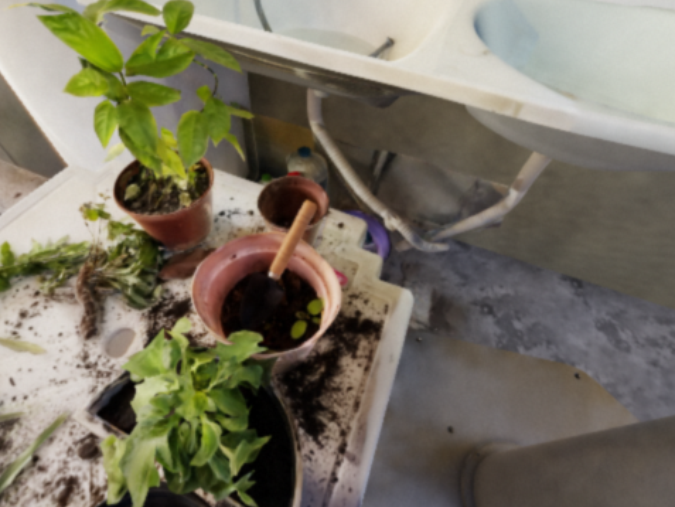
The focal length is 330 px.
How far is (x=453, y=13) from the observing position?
0.617 m

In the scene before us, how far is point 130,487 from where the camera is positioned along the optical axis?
0.224 meters

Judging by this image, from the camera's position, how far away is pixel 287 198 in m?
0.523

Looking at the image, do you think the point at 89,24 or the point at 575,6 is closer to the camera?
the point at 89,24

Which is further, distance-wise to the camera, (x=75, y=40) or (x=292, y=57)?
(x=292, y=57)

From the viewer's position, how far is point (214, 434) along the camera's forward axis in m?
0.232

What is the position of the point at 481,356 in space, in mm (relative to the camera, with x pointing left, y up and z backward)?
(-316, -230, -819)

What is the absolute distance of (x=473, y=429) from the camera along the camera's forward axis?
728 mm

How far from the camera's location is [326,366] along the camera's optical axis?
434mm

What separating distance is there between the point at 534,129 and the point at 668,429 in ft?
1.376

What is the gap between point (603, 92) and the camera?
778mm

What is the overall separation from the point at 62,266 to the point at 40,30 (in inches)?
20.01

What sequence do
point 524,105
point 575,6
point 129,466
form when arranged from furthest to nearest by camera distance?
point 575,6
point 524,105
point 129,466

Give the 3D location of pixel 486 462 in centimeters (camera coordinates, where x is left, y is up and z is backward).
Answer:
(-25.8, -37.4, -66.5)

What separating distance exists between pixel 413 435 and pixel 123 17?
94.7 centimetres

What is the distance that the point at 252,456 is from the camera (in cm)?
26.5

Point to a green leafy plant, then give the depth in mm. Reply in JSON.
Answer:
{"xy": [210, 472], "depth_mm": 249}

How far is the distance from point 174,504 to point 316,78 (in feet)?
1.837

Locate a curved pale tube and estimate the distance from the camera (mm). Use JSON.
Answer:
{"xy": [520, 186], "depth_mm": 957}

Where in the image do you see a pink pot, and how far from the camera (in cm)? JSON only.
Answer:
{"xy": [227, 258], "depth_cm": 37.7}
